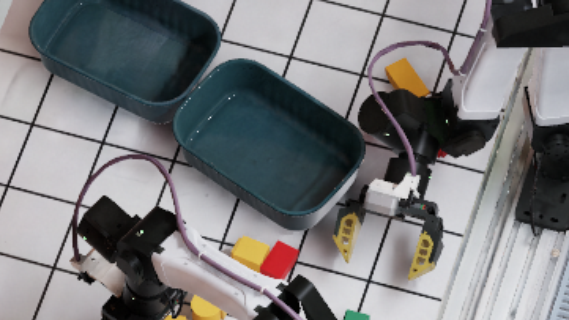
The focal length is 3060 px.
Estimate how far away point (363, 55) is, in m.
4.124
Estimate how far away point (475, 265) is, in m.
4.003
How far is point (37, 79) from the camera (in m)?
4.141
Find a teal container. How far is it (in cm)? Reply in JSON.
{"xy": [240, 150], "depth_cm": 406.7}
